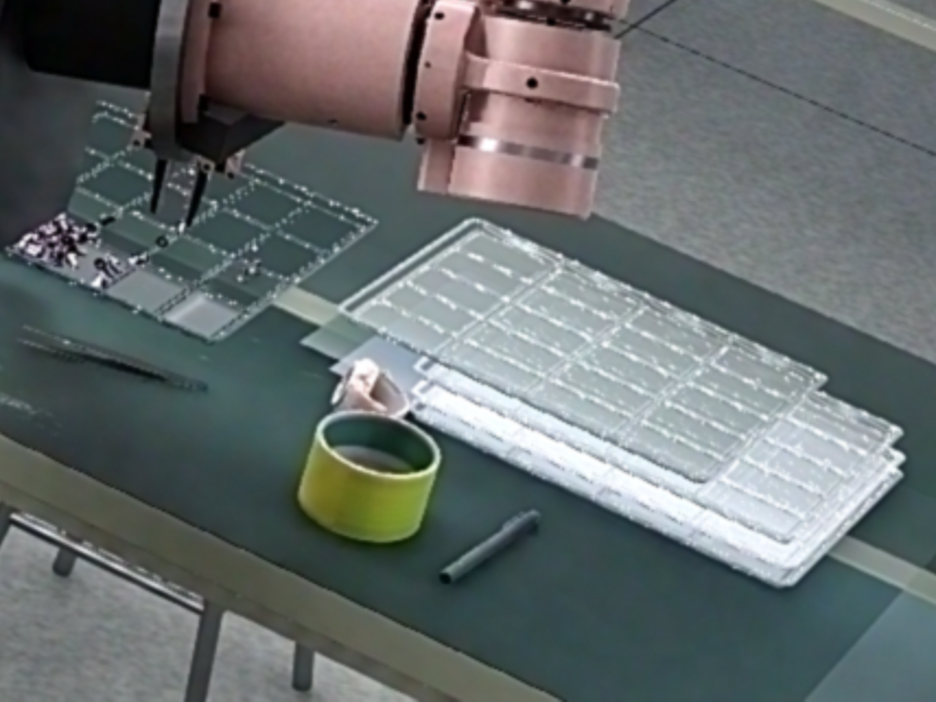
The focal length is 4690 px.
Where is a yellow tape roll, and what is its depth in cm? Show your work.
Position in the image: (383, 460)
Edge pixels: (308, 458), (428, 494)
Apparent size = √((428 − 308)² + (494 − 458)²) = 125 px
Physical size ≈ 8.4 cm
Depth = focal length × physical size / apparent size = 4690 × 8.4 / 125 = 315.2 cm
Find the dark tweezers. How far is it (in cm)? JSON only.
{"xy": [132, 368], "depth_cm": 327.5}
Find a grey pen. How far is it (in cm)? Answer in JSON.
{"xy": [504, 534], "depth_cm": 318.7}
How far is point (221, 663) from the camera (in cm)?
449.2
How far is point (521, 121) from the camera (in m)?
2.715
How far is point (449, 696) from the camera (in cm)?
311.1
